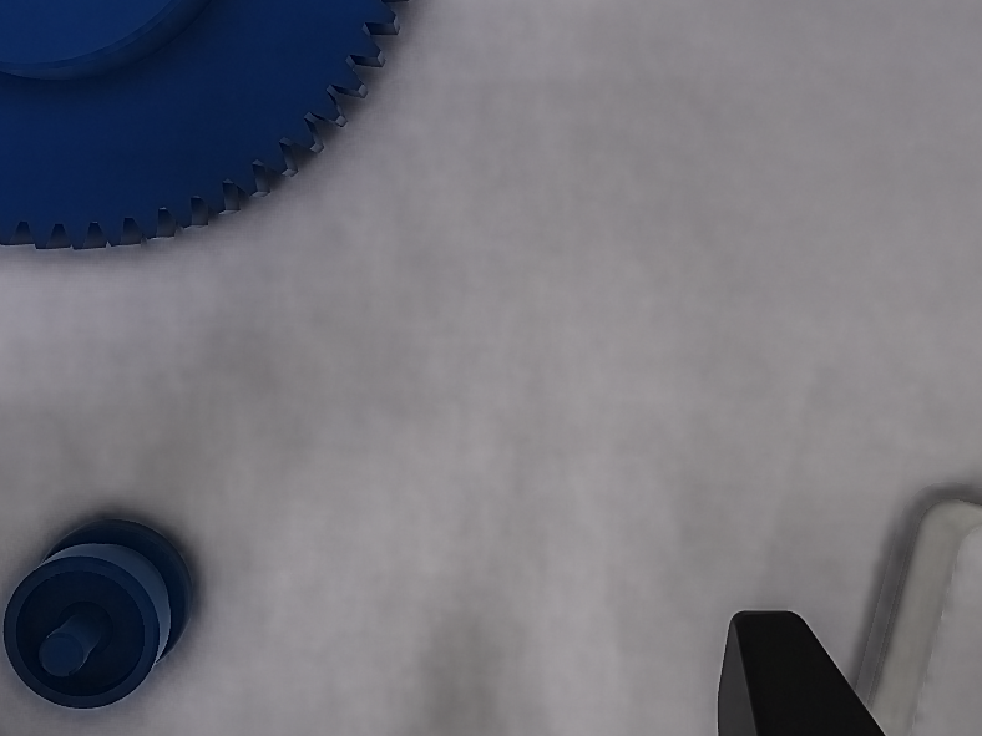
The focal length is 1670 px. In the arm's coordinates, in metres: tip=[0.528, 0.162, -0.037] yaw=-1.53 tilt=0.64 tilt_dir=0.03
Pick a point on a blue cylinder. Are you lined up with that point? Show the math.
Blue cylinder: pixel (91, 580)
Spot straight below the gripper: (380, 515)
Gap right in the picture ≈ -0.025 m
Gap up in the picture ≈ -0.004 m
Picture right, in the arm's axes = (cos(yaw), sin(yaw)) = (cos(-1.53), sin(-1.53)) = (0.041, -0.999)
Picture up, in the arm's axes = (-sin(yaw), cos(yaw)) = (0.999, 0.041)
Move = gap right · picture right + gap up · picture up = -0.025 · (0.041, -0.999) + (-0.004) · (0.999, 0.041) = (-0.005, 0.025) m
Target = tip + move = (0.528, 0.162) + (-0.005, 0.025) = (0.523, 0.187) m
Distance to move = √((-0.005)² + 0.025²) = 0.025 m
Lined up (within 0.02 m)? 0.025 ≥ 0.02, so no
